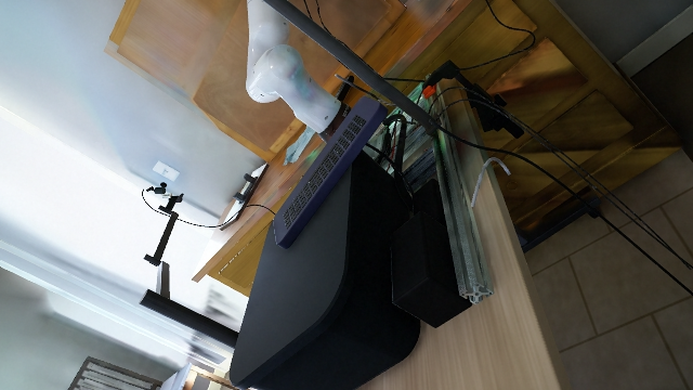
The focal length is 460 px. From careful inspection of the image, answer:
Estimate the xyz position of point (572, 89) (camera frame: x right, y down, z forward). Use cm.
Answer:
(65.3, -30.6, 131.8)

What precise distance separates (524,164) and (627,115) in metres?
0.319

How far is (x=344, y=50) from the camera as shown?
3.157 feet

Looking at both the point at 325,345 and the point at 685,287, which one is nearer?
the point at 325,345

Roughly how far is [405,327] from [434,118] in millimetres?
517

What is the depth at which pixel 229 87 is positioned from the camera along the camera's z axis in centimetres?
185.9

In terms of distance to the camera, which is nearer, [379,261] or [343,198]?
[379,261]

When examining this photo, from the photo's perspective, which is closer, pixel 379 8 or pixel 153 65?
pixel 379 8

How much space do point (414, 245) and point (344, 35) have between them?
1.141 metres

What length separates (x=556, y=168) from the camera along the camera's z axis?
149.2cm

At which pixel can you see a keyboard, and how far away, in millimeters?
[289,213], 1008 millimeters

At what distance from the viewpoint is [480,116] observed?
1.217 meters

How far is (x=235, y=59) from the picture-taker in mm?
1777

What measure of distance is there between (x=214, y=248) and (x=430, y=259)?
1.468 metres

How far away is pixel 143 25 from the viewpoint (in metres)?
1.731

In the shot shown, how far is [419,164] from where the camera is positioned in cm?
103.3

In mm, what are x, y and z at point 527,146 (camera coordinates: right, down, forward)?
(578, -154, 1453)

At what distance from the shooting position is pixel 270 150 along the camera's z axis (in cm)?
204.0

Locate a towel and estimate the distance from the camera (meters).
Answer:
[296,150], 1.719 meters
